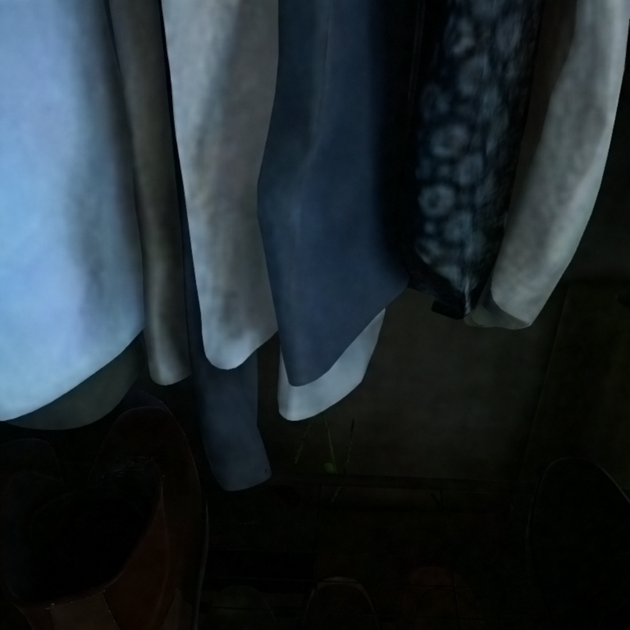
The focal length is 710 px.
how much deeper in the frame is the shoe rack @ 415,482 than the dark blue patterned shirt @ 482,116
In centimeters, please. 45.8
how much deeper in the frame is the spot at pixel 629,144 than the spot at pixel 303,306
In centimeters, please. 53.1
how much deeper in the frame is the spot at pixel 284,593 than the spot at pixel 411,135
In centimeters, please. 95.0
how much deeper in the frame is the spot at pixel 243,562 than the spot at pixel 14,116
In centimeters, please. 90.9
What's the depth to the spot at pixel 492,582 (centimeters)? 100.8
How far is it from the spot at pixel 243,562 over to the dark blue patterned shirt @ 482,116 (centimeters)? 102.8
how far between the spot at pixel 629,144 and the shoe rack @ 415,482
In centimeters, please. 41.5
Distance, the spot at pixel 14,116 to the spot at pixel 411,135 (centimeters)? 11.6
